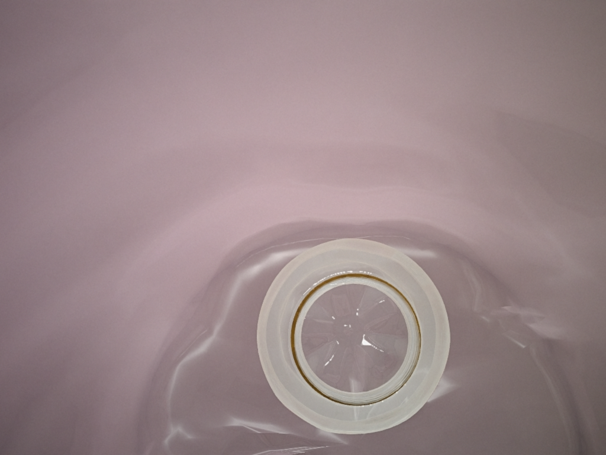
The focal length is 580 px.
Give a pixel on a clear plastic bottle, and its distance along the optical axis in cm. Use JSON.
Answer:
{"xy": [351, 287], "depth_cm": 27.8}

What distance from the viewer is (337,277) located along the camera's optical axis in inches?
5.36

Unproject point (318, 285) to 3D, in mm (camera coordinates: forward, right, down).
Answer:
(136, 4, 13)

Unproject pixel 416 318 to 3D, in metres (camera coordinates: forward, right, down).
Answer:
(0.134, 0.026, 0.021)

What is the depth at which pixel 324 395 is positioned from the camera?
0.434ft

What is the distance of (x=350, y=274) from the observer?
0.447 ft

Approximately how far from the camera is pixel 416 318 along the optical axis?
0.13 meters

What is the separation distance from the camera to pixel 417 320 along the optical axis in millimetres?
134

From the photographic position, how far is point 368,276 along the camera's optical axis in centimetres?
13.6

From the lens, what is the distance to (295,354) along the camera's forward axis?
13.4 cm

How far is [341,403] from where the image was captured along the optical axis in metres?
0.13

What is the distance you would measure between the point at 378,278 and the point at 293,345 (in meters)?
0.03
